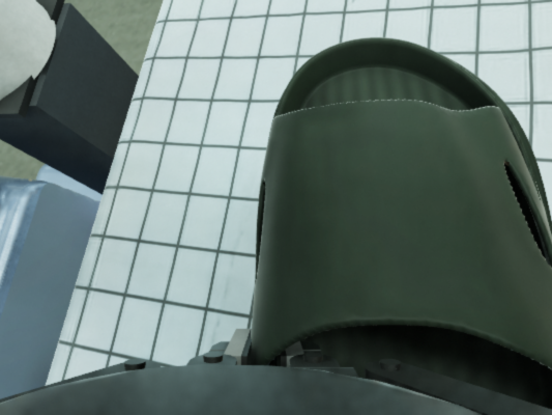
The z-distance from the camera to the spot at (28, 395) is 0.022m.
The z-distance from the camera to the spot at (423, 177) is 0.132m.
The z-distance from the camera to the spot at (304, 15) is 0.407m.
